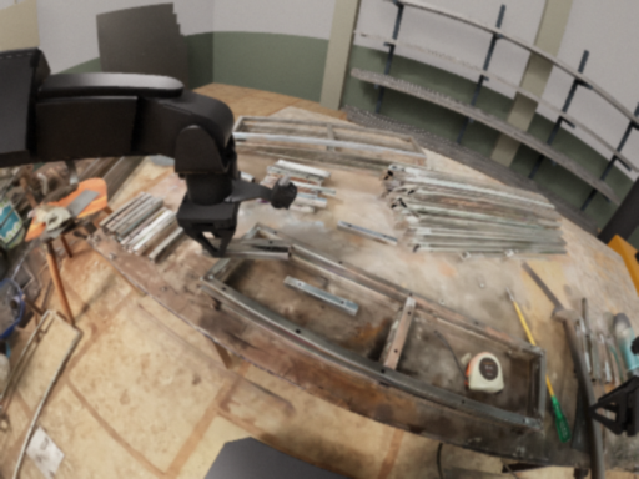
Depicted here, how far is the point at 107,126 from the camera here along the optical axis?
18.8 cm

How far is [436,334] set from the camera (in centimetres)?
40.6

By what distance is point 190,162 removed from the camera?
0.812 feet

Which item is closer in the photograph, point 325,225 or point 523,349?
point 523,349

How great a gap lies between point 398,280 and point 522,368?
0.304 m

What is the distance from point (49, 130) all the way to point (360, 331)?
0.469m

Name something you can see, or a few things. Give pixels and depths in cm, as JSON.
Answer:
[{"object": "long steel tube", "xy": [414, 207], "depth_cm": 56.9}]

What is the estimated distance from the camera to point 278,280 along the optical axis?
463mm

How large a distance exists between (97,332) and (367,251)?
1.403 meters

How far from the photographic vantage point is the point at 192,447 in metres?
0.808

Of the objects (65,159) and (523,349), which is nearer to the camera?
(65,159)

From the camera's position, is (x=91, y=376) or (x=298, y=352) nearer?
(x=298, y=352)

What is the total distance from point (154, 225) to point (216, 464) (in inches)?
29.48

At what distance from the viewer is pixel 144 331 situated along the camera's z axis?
3.674ft

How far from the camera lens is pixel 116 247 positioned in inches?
17.74

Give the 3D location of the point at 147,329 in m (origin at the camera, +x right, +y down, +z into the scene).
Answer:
(-0.840, 0.443, 1.129)

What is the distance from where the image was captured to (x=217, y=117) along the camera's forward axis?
239mm

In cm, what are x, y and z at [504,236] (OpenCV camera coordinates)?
(46.7, -0.8, 59.2)
